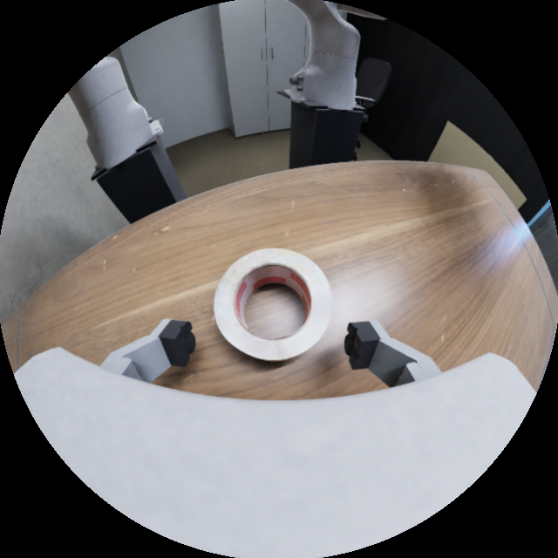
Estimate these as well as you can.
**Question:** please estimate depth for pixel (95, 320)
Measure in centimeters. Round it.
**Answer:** 12cm

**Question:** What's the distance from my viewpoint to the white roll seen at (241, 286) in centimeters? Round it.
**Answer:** 11cm

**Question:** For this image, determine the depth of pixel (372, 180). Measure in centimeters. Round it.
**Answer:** 19cm

